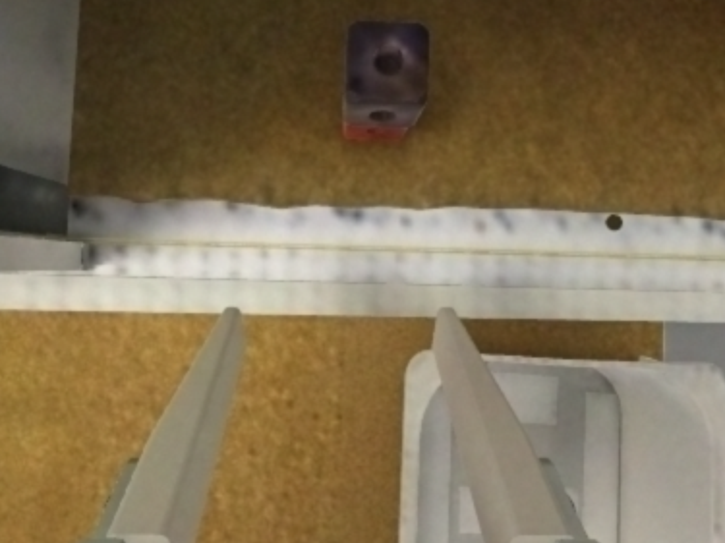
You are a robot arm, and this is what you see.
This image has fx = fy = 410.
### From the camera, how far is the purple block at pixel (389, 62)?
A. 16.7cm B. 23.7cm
A

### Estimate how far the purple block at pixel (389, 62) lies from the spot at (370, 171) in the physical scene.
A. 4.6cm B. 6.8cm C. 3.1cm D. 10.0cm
B

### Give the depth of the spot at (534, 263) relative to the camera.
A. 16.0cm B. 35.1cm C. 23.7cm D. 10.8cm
C

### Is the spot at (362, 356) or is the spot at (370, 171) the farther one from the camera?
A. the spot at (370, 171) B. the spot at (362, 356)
B

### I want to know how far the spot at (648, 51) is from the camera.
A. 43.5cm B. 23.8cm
B

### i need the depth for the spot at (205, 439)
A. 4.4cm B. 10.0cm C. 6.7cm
B

